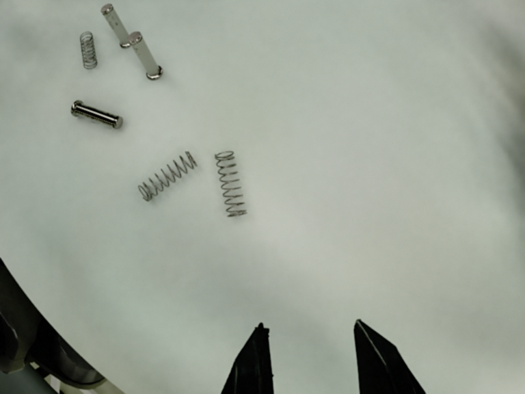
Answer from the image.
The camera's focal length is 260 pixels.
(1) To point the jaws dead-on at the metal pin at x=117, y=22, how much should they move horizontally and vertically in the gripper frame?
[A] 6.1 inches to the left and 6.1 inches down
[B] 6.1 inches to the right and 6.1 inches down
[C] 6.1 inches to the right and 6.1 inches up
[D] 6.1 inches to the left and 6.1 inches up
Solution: D
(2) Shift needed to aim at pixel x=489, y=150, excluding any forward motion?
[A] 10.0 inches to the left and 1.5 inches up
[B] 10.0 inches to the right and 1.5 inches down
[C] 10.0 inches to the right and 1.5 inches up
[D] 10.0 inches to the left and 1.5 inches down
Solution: C
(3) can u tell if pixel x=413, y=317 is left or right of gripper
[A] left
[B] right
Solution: B
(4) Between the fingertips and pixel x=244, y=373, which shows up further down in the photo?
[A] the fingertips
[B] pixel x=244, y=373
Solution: B
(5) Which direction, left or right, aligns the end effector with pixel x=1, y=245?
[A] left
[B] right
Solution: A
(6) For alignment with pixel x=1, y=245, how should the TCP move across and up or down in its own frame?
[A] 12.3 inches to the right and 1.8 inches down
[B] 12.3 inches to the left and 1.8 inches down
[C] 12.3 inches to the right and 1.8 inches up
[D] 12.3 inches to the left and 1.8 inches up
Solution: B
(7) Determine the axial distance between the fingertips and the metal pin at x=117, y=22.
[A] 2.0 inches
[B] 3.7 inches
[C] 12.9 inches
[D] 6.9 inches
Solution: D
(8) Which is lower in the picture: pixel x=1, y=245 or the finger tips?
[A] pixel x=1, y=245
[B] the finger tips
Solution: B
